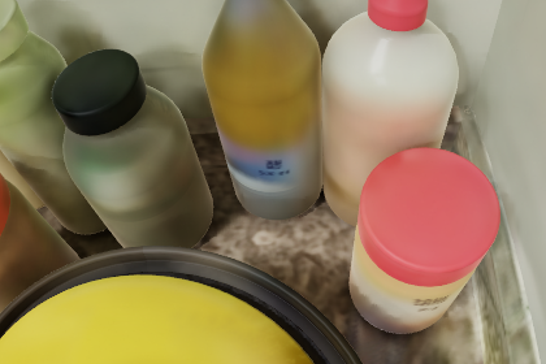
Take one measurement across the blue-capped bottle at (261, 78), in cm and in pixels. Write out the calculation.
Actual size: about 6.5 cm
Opposite edges: (204, 80), (321, 76)
Size in pixels = sqrt((321 - 204)^2 + (80 - 76)^2) = 117 px
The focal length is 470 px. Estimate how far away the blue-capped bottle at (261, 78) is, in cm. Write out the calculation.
Depth = focal length * actual size / size in pixels = 470 * 6.5 / 117 = 26.1 cm
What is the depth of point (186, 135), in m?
0.287
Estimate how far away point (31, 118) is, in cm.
24.9
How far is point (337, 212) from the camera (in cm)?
33.9
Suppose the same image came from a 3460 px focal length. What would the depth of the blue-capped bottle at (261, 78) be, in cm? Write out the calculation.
Depth = focal length * actual size / size in pixels = 3460 * 6.5 / 117 = 192.2 cm
